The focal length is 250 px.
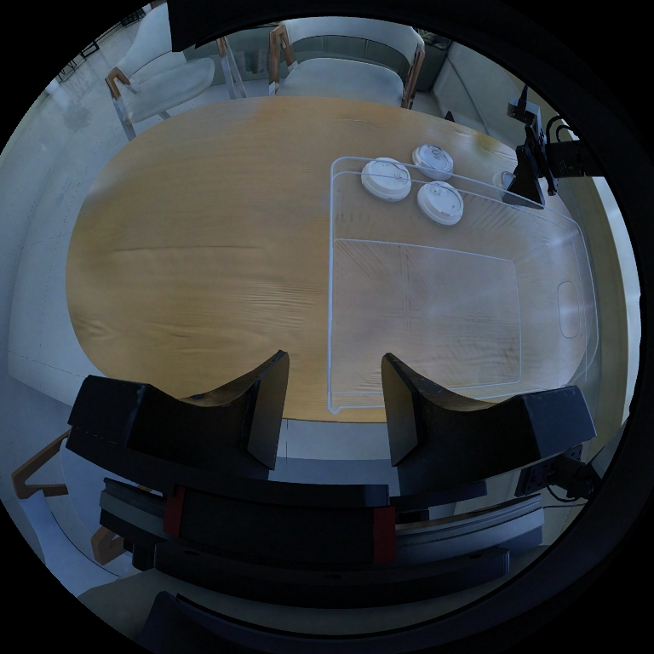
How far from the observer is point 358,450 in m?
0.89

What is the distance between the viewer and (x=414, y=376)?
0.10 meters

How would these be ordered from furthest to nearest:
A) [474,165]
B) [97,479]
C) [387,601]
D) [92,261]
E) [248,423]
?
1. [97,479]
2. [474,165]
3. [92,261]
4. [248,423]
5. [387,601]

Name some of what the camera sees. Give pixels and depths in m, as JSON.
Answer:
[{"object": "chair", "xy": [185, 87], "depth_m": 0.551}, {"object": "clear bin", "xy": [397, 289], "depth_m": 0.337}]

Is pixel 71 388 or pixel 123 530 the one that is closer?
pixel 123 530

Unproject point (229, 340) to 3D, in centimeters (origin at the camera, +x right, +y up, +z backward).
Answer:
(-13.0, -1.8, -32.1)

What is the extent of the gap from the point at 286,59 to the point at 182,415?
1.11 m

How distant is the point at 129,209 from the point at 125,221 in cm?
2.7

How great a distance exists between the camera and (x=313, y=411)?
0.32 meters

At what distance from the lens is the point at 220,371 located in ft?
1.04

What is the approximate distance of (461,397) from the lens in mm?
76

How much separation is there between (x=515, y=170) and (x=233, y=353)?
57.0 cm

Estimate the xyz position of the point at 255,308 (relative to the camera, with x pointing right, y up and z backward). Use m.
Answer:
(-0.094, 0.024, -0.327)

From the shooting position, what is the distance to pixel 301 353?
32.5 centimetres

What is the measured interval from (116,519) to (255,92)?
1.81 metres

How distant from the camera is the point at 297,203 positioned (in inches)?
13.56

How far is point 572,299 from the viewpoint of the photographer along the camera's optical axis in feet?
1.19

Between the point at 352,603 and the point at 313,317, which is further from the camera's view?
the point at 313,317
